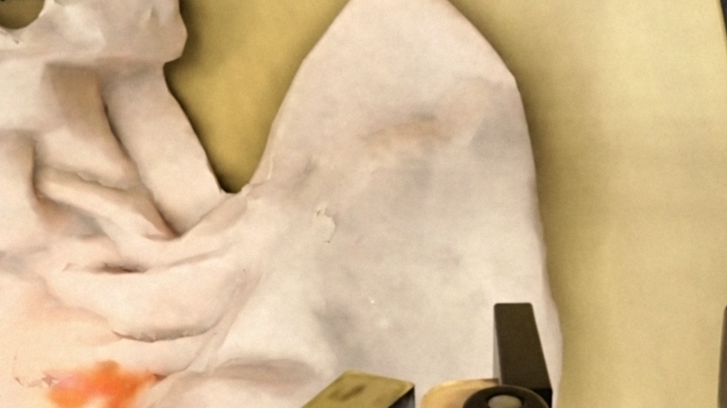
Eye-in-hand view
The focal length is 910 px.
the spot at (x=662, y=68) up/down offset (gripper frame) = 4.1 cm up
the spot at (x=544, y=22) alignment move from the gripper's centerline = 0.8 cm left, 5.4 cm up
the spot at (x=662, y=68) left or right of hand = Right
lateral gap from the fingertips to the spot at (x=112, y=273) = 12.1 cm left
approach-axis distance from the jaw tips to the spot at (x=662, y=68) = 9.4 cm
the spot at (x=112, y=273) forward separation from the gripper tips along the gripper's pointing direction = 6.9 cm
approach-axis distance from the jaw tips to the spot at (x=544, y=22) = 9.3 cm
